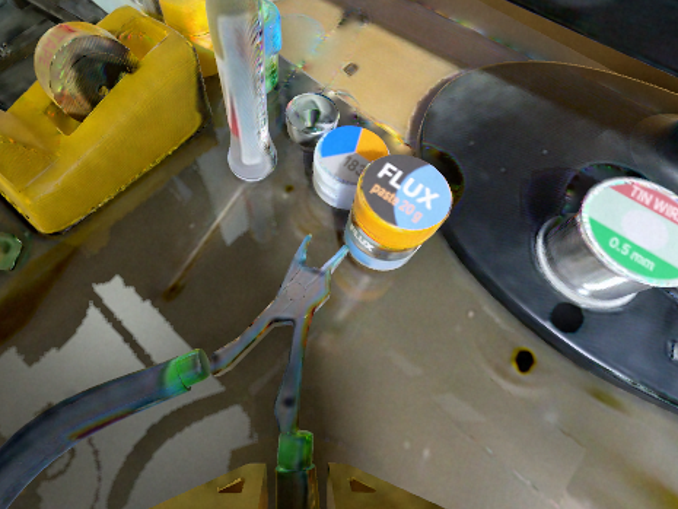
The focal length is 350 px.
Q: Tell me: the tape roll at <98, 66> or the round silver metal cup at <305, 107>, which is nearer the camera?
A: The tape roll
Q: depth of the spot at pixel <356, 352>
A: Roughly 14.3 cm
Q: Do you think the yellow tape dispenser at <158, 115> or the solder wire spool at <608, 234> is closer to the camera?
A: The solder wire spool
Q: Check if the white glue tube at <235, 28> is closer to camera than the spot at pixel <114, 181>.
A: Yes
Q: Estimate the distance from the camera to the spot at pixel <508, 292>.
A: Roughly 15.3 cm
